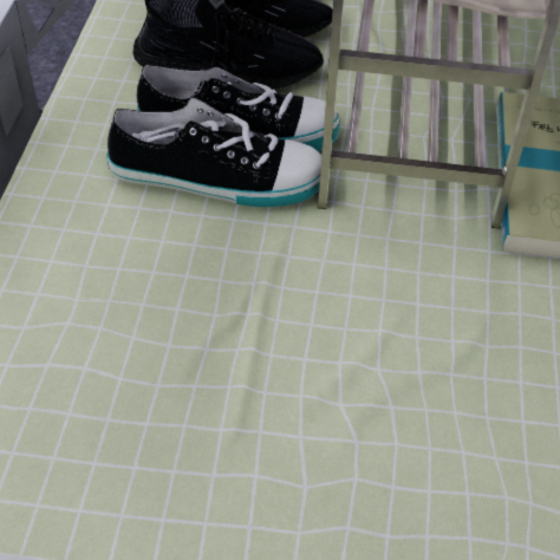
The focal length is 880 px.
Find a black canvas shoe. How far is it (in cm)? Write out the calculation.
Location: (210, 143)
Endpoints: (206, 196), (223, 113)
Span in pixels = √((223 - 206)² + (196 - 113)²) = 85 px
True span ≈ 10.2 cm
Depth = focal length · true span / span in pixels = 880 · 10.2 / 85 = 105.6 cm
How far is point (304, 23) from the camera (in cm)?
129.1
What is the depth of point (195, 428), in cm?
87.7
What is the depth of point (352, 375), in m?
0.924
